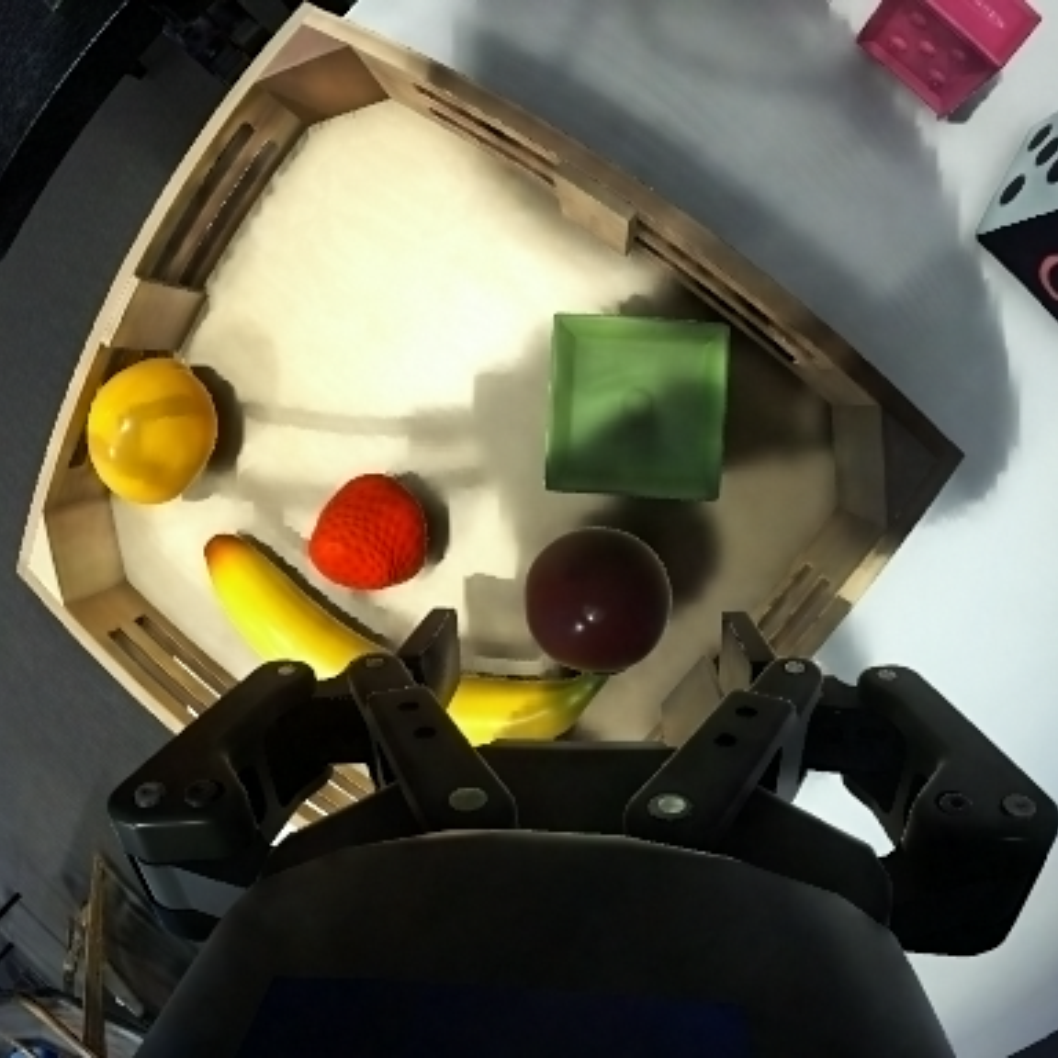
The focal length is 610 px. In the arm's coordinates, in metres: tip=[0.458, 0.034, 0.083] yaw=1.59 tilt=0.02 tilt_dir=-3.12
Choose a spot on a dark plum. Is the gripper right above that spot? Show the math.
Dark plum: at (582, 618)
Where the gripper would land: (591, 601)
Gap right in the image ≈ -0.003 m
Gap up in the image ≈ -0.005 m
Image right, in the arm's axes = (cos(yaw), sin(yaw)) = (cos(1.59), sin(1.59)) = (-0.019, 1.000)
Image up, in the arm's axes = (-sin(yaw), cos(yaw)) = (-1.000, -0.019)
Move = gap right × image right + gap up × image up = -0.003 × (-0.019, 1.000) + (-0.005) × (-1.000, -0.019) = (0.005, -0.003) m
Goal = tip + move = (0.458, 0.034) + (0.005, -0.003) = (0.463, 0.031) m
Distance to move = √(0.005² + (-0.003)²) = 0.006 m
Lined up (within 0.02 m)? 0.006 < 0.02, so yes
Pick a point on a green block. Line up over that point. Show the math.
Green block: at (659, 387)
Where the gripper would land: (591, 601)
Gap right in the image ≈ 0.021 m
Gap up in the image ≈ 0.070 m
Image right, in the arm's axes = (cos(yaw), sin(yaw)) = (cos(1.59), sin(1.59)) = (-0.019, 1.000)
Image up, in the arm's axes = (-sin(yaw), cos(yaw)) = (-1.000, -0.019)
Move = gap right × image right + gap up × image up = 0.021 × (-0.019, 1.000) + 0.070 × (-1.000, -0.019) = (-0.070, 0.020) m
Goal = tip + move = (0.458, 0.034) + (-0.070, 0.020) = (0.388, 0.054) m
Distance to move = √((-0.070)² + 0.020²) = 0.073 m
Already lined up (within 0.02 m)? 0.073 ≥ 0.02, so no
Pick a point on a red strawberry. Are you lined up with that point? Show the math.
Red strawberry: at (359, 544)
Where the gripper would land: (591, 601)
Gap right in the image ≈ -0.080 m
Gap up in the image ≈ 0.019 m
Image right, in the arm's axes = (cos(yaw), sin(yaw)) = (cos(1.59), sin(1.59)) = (-0.019, 1.000)
Image up, in the arm's axes = (-sin(yaw), cos(yaw)) = (-1.000, -0.019)
Move = gap right × image right + gap up × image up = -0.080 × (-0.019, 1.000) + 0.019 × (-1.000, -0.019) = (-0.017, -0.080) m
Goal = tip + move = (0.458, 0.034) + (-0.017, -0.080) = (0.441, -0.046) m
Distance to move = √((-0.017)² + (-0.080)²) = 0.082 m
Lined up (within 0.02 m)? 0.082 ≥ 0.02, so no
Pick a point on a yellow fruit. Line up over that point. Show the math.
Yellow fruit: at (152, 406)
Where the gripper would land: (591, 601)
Gap right in the image ≈ -0.167 m
Gap up in the image ≈ 0.072 m
Image right, in the arm's axes = (cos(yaw), sin(yaw)) = (cos(1.59), sin(1.59)) = (-0.019, 1.000)
Image up, in the arm's axes = (-sin(yaw), cos(yaw)) = (-1.000, -0.019)
Move = gap right × image right + gap up × image up = -0.167 × (-0.019, 1.000) + 0.072 × (-1.000, -0.019) = (-0.069, -0.168) m
Goal = tip + move = (0.458, 0.034) + (-0.069, -0.168) = (0.389, -0.134) m
Distance to move = √((-0.069)² + (-0.168)²) = 0.182 m
Already lined up (within 0.02 m)? 0.182 ≥ 0.02, so no
